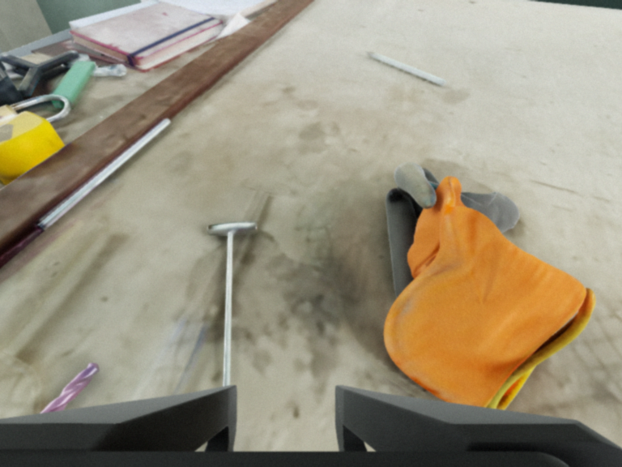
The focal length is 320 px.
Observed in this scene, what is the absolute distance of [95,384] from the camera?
16.7 cm

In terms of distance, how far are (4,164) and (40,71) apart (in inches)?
8.88

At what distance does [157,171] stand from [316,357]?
0.227 meters

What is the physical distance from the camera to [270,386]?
0.175 meters

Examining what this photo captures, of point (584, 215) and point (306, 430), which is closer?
point (306, 430)

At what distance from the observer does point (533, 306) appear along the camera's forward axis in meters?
0.160

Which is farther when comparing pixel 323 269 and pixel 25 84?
pixel 25 84

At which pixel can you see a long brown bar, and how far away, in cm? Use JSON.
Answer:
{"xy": [22, 207], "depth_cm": 23.0}

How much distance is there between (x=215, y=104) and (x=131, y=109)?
3.82 inches

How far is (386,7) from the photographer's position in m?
0.714

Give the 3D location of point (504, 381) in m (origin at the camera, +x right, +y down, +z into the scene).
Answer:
(0.097, 0.075, 0.169)

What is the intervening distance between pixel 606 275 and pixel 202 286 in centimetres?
29.0

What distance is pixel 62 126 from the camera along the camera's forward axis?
334 millimetres

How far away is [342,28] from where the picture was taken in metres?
0.604

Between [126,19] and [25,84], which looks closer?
[25,84]

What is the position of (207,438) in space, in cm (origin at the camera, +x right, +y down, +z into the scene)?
(-2.4, 4.6, 7.0)

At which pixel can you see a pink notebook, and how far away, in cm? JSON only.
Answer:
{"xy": [176, 27], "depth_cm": 50.8}

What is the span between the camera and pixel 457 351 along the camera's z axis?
168mm

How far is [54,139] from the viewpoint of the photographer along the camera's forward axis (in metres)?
0.283
